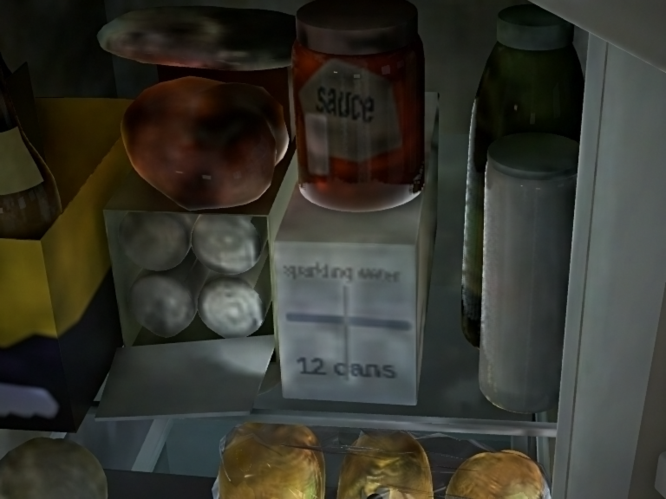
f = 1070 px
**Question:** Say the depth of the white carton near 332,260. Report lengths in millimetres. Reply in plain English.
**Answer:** 610 mm or so.

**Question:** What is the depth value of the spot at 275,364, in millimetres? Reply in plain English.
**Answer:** 695 mm, roughly.

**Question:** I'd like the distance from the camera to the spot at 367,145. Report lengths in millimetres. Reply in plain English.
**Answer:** That's 616 mm.

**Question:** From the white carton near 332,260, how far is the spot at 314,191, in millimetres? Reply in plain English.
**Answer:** I get 54 mm.

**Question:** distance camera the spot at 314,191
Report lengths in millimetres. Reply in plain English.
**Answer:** Looks like 644 mm.

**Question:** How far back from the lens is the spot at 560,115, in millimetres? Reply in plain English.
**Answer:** Around 609 mm.

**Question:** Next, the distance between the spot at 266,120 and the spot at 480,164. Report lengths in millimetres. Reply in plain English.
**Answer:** Just about 132 mm.

